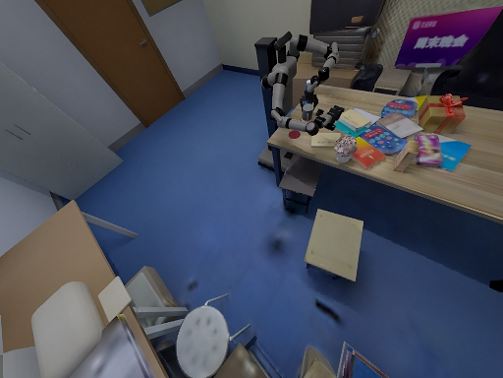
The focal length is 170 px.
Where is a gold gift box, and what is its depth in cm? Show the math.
Location: (439, 114)
Edge pixels: (440, 132), (442, 95)
Span in the image = sqrt((442 - 440)**2 + (132 - 95)**2) = 37 px
Real span ~ 22.7 cm
Distance from the camera = focal length * real span / span in the image = 170 * 22.7 / 37 = 104.3 cm
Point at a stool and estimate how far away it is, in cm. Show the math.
Location: (298, 176)
Edge pixels: (282, 177), (315, 188)
Span in the image = sqrt((315 - 282)**2 + (188 - 177)**2) = 35 px
Real span ~ 28.8 cm
Distance from the camera = focal length * real span / span in the image = 170 * 28.8 / 35 = 139.9 cm
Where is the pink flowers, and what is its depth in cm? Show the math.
Location: (341, 146)
Edge pixels: (337, 140), (352, 155)
Span in the image = sqrt((352 - 337)**2 + (155 - 140)**2) = 21 px
Real span ~ 12.8 cm
Distance from the camera = focal length * real span / span in the image = 170 * 12.8 / 21 = 103.6 cm
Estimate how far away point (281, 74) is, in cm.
108.8
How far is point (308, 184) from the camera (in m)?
1.44
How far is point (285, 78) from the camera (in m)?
1.10
